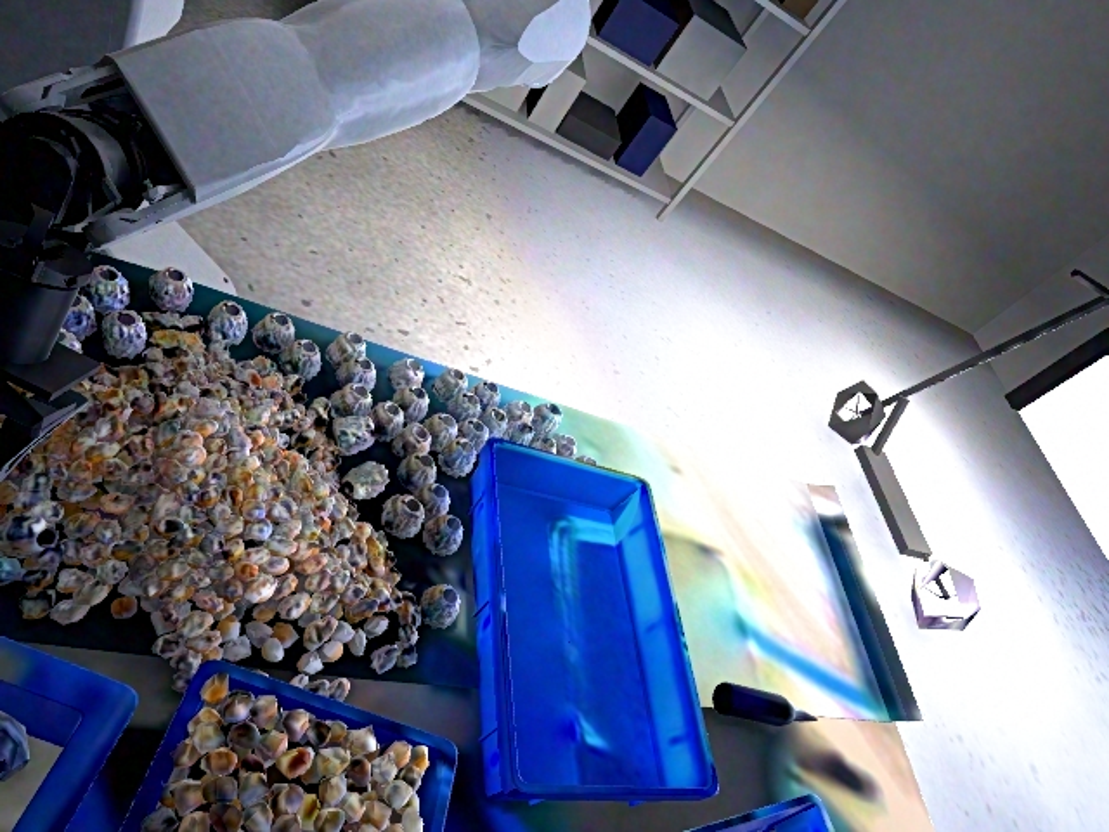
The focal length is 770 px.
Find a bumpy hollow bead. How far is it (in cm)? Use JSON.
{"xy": [174, 290], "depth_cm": 77.1}
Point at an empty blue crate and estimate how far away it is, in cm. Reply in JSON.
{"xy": [584, 659], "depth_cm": 81.3}
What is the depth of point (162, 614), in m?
0.588
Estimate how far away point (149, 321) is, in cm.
75.9
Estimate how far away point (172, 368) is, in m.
0.727
